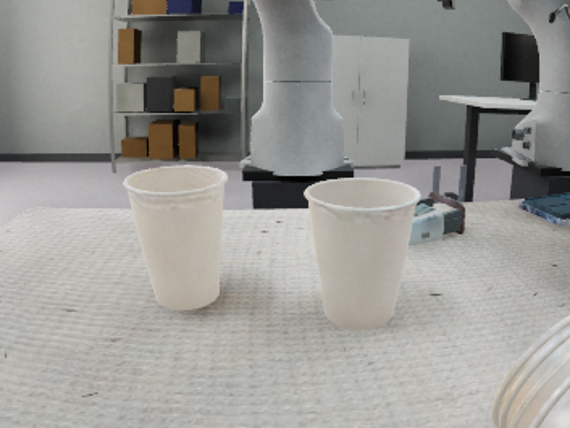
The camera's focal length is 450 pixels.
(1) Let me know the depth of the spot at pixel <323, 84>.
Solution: approximately 651 millimeters
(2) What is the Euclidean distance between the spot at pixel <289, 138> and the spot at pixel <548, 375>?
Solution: approximately 557 millimeters
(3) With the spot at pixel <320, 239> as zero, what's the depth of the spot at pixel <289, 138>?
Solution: approximately 381 millimeters
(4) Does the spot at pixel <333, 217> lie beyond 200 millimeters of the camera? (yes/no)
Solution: yes
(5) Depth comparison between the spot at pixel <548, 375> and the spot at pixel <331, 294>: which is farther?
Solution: the spot at pixel <331, 294>
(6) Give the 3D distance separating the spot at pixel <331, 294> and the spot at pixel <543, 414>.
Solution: approximately 169 millimeters
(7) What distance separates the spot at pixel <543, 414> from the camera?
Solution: approximately 132 millimeters
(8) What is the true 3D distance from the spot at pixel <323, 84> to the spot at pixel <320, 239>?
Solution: approximately 430 millimeters
